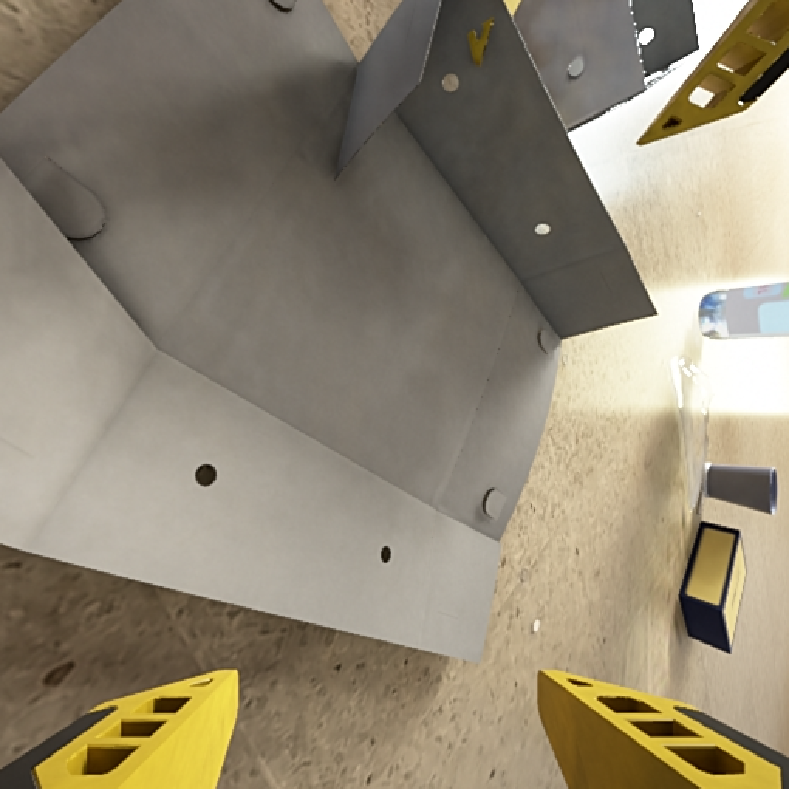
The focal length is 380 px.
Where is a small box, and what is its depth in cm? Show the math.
Location: (710, 597)
Edges: (701, 641), (723, 526)
Size in the image = √((723 - 701)² + (641 - 526)²) = 117 px
Physical size ≈ 18.4 cm
Depth = focal length × physical size / size in the image = 380 × 18.4 / 117 = 59.8 cm
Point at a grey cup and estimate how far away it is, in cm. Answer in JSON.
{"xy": [724, 477], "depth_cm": 63.9}
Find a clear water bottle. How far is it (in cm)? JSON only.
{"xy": [727, 313], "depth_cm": 62.3}
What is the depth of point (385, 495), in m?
0.23
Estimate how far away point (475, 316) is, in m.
0.28
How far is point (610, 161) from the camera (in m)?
0.44
